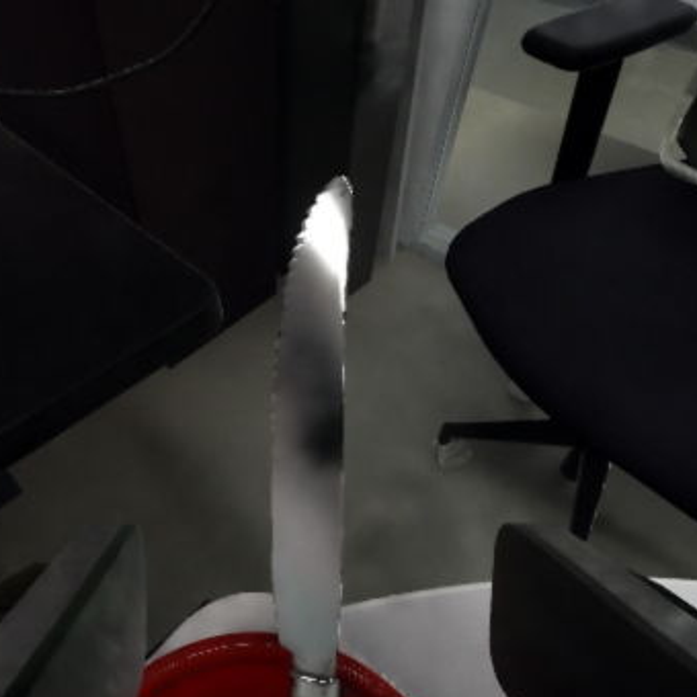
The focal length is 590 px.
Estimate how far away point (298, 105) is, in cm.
109.5
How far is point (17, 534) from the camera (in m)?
1.030
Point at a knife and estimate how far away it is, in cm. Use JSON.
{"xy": [310, 306], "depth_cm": 12.7}
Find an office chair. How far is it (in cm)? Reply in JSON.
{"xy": [601, 304], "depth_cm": 72.3}
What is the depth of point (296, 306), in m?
0.128
